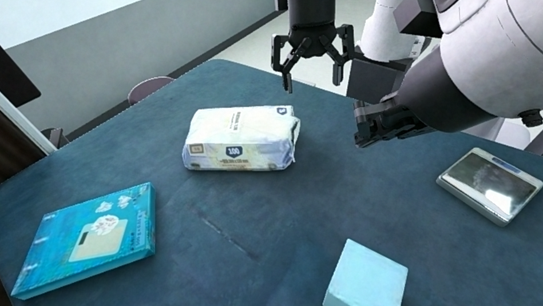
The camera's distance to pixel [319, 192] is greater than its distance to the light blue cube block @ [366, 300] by 17.1 cm.
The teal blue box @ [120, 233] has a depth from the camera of 39.7 cm.
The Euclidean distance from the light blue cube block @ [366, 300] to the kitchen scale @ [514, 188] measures 33.3 cm.
